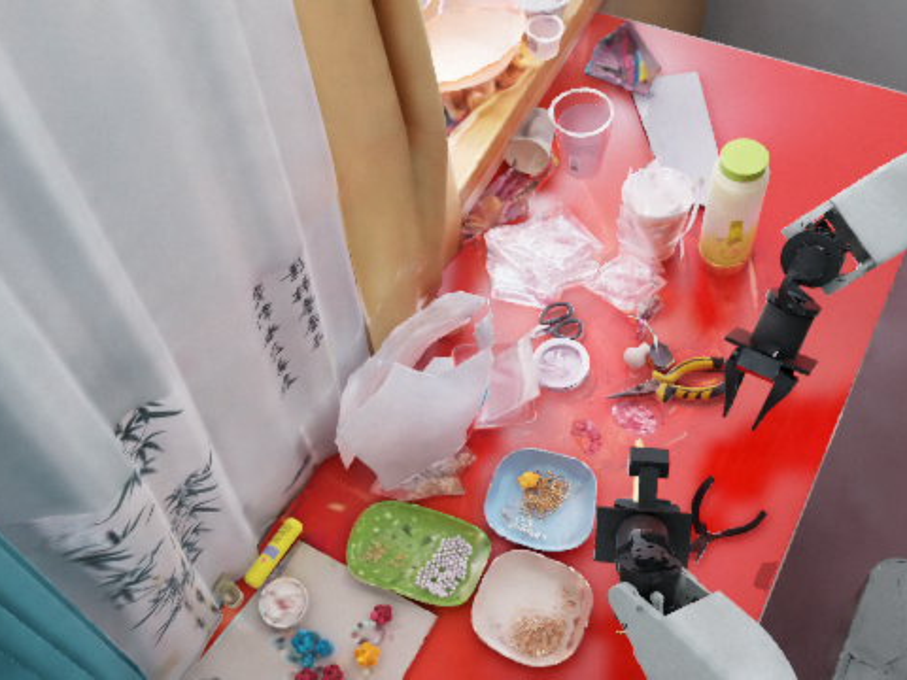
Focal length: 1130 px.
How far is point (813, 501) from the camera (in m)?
2.178
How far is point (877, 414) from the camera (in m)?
2.251
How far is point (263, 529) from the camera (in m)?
1.510
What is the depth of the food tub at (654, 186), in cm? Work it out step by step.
Physical size ≈ 14.3 cm
Edges: (625, 258), (675, 170)
Size in pixels = sqrt((675 - 625)^2 + (258 - 170)^2) = 101 px
Depth = focal length * physical size / size in pixels = 1130 * 14.3 / 101 = 160.0 cm
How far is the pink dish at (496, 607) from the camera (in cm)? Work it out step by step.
Physical size ≈ 13.7 cm
Edges: (478, 587), (585, 630)
Size in pixels = sqrt((585 - 478)^2 + (630 - 587)^2) = 115 px
Depth = focal length * physical size / size in pixels = 1130 * 13.7 / 115 = 134.6 cm
